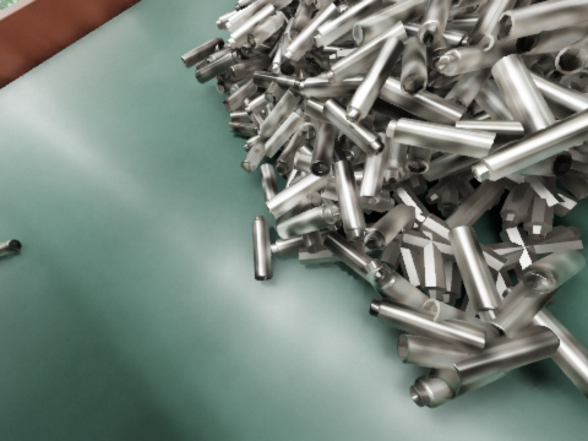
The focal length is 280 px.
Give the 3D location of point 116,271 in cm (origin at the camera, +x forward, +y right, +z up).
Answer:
(10.2, -6.6, -1.9)

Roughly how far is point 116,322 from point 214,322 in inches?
1.42

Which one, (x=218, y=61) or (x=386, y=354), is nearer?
(x=386, y=354)

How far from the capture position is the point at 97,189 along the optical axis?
0.426 ft

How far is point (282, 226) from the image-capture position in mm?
78

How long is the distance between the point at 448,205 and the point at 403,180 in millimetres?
15

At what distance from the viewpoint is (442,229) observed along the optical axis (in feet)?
0.225

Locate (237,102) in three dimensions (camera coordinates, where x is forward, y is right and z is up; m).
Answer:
(0.112, -0.023, 0.048)

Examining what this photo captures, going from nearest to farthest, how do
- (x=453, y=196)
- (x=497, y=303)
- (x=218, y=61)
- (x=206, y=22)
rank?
(x=497, y=303) < (x=453, y=196) < (x=218, y=61) < (x=206, y=22)

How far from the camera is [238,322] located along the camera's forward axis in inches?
3.20

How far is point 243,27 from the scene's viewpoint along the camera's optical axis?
4.14 inches

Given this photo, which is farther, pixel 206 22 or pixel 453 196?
pixel 206 22

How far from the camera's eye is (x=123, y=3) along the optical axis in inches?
9.92

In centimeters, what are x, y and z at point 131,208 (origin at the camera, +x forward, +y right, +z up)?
(11.7, -7.0, 0.5)

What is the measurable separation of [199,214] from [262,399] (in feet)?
0.218

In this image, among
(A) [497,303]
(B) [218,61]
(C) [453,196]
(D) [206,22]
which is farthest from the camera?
(D) [206,22]

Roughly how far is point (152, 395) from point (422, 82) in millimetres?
106

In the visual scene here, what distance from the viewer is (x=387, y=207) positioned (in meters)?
0.078

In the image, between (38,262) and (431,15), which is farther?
(38,262)

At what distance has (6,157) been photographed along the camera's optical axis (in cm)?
16.8

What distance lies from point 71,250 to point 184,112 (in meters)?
0.084

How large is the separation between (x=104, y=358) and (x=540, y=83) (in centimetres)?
13.5

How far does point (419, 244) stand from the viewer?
70 millimetres
